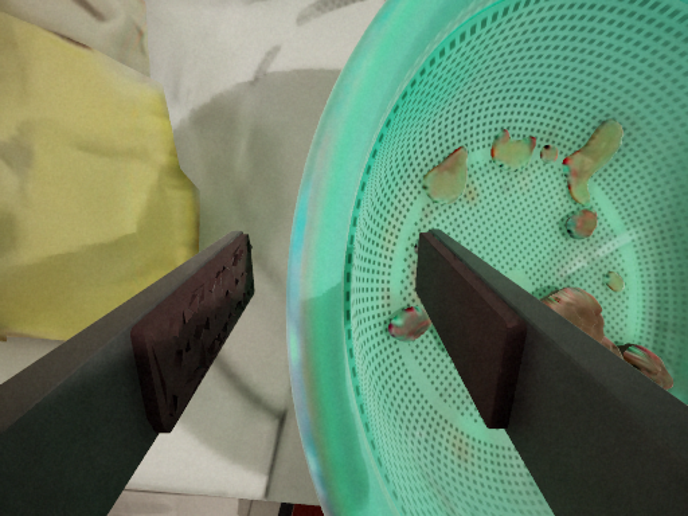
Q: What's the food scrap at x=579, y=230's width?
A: My estimate is 0.8 inches.
